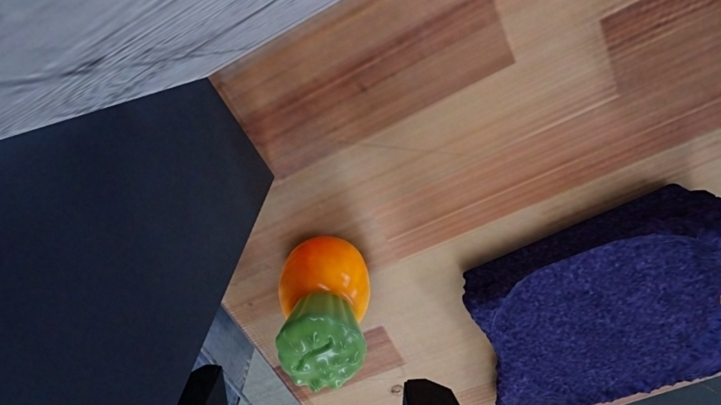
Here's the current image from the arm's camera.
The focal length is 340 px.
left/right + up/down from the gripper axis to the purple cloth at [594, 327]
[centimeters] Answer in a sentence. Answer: The alignment correction needed for the purple cloth at [594, 327] in the gripper's own frame is 11.7 cm right and 2.1 cm down.
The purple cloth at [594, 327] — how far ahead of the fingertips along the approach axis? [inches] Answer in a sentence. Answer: In the pointing direction, the distance still to close between the jaws and the purple cloth at [594, 327] is 1.6 in.
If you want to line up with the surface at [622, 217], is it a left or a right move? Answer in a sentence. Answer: To reach the surface at [622, 217], the hand has to go right.
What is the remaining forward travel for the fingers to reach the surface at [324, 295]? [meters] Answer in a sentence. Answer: The axial distance from the jaws to the surface at [324, 295] is 0.028 m.
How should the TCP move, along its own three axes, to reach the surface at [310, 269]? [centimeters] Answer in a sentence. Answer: In the end effector's frame, the offset from the fingertips to the surface at [310, 269] is 0.4 cm left, 1.1 cm up and 3.8 cm forward.
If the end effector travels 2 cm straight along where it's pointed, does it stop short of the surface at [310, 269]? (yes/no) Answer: yes
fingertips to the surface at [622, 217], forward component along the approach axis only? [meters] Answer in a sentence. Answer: The fingertips would draw level with the surface at [622, 217] after a forward move of 0.048 m.
